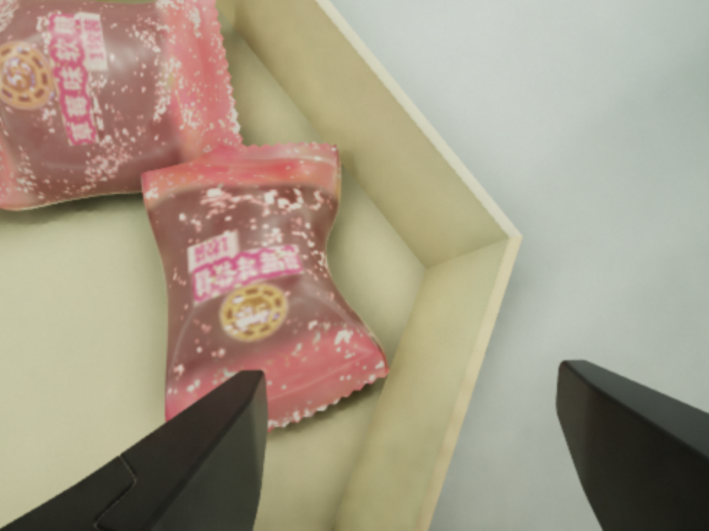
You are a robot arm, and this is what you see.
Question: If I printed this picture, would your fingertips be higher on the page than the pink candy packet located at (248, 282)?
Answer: No.

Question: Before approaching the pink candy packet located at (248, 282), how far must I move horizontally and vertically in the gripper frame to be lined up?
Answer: 32 millimeters left, 10 millimeters up.

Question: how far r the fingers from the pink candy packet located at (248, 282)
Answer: ~45 millimeters.

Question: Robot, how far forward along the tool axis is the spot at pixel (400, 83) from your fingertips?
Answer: ~97 millimeters.

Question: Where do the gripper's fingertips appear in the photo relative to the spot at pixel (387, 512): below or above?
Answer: Above.

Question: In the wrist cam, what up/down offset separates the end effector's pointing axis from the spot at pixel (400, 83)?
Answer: 48 millimeters up.

